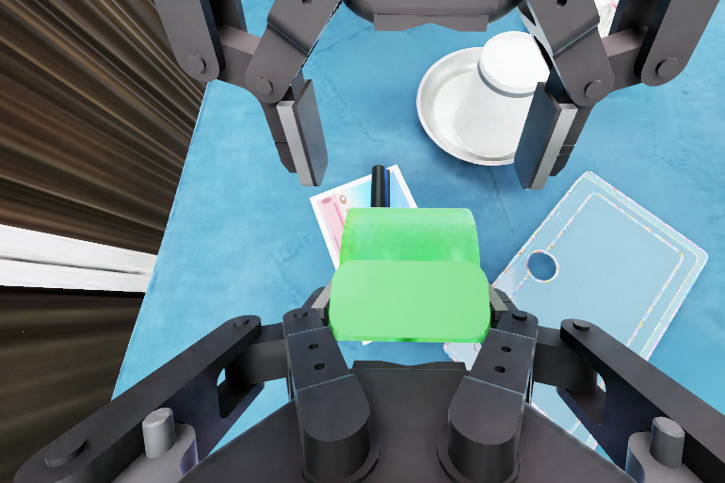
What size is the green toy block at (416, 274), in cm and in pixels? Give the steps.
Physical size ≈ 5.8 cm
Edges: (333, 273), (485, 275)
Apparent size = √((485 - 333)² + (275 - 273)²) = 152 px
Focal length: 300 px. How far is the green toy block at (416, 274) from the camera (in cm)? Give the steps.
Depth = focal length · physical size / apparent size = 300 · 5.8 / 152 = 11.4 cm
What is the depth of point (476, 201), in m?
0.28
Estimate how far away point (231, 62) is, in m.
0.09
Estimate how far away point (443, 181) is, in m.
0.29
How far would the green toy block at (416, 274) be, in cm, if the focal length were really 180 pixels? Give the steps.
Depth = focal length · physical size / apparent size = 180 · 5.8 / 152 = 6.9 cm
